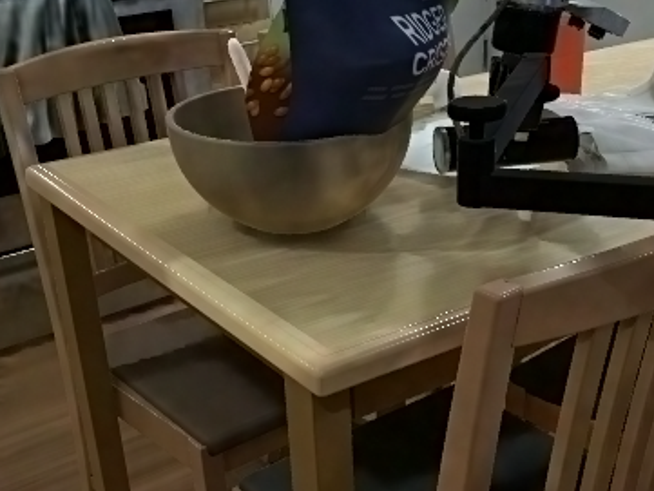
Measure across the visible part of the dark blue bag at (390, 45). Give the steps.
Real span ≈ 16.4 cm
Edge pixels: (290, 40), (448, 48)
Apparent span = √((448 - 290)² + (48 - 40)²) = 158 px
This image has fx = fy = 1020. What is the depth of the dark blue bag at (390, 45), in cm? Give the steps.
Depth = focal length × real span / apparent span = 1020 × 16.4 / 158 = 105.9 cm
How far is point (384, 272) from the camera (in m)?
1.060
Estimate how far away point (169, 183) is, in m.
1.335
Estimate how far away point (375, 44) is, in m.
1.003
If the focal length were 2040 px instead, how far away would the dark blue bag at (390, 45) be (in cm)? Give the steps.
Depth = focal length × real span / apparent span = 2040 × 16.4 / 158 = 211.7 cm
